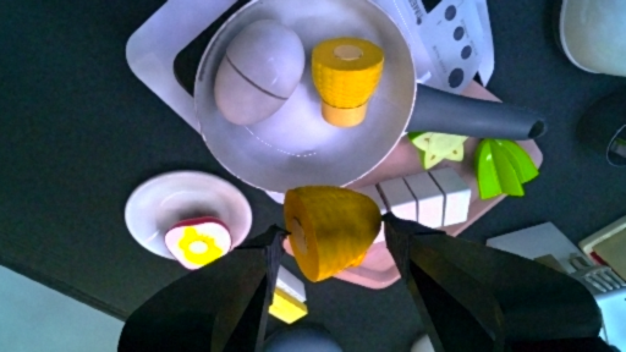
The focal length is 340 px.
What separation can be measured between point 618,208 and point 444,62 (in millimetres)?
330

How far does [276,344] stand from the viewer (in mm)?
397

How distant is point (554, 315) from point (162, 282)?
0.349 meters

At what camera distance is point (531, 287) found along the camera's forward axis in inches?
2.87

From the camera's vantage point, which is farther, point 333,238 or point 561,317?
point 333,238

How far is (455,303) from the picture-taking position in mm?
114

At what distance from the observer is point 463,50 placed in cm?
21.9

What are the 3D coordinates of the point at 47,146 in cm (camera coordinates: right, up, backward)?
(-18.8, 2.1, -24.2)

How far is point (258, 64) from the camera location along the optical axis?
0.513ft

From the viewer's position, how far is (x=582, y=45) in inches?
8.99

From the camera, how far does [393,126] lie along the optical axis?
0.207 metres

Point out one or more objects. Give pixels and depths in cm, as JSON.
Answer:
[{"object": "white egg", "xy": [240, 95], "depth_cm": 16.5}, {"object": "green half star fruit", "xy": [506, 160], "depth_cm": 27.0}]

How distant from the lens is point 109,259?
0.315 m

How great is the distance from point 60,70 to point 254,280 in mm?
202

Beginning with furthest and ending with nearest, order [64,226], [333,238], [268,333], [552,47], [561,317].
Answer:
[268,333]
[64,226]
[552,47]
[333,238]
[561,317]

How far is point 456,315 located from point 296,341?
1.062 feet

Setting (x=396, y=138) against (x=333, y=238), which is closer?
(x=333, y=238)

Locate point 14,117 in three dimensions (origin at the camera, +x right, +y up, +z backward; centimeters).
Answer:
(-19.8, 3.8, -22.7)
